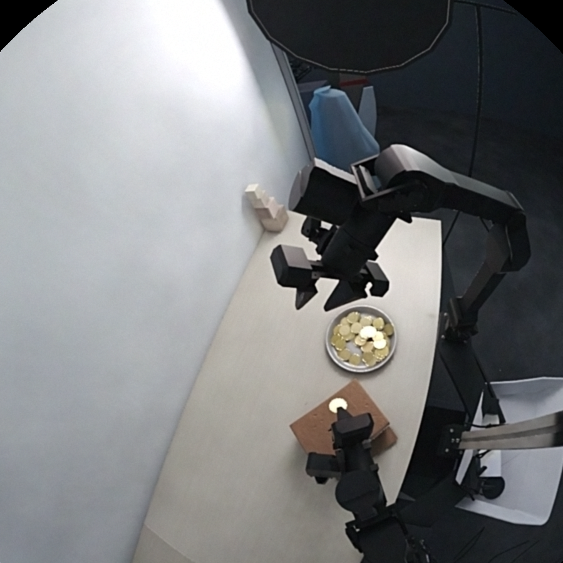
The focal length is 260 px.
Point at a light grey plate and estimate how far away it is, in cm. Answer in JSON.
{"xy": [379, 314], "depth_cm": 73.2}
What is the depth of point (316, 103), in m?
1.46
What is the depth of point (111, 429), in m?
0.53
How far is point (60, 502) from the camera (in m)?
0.35
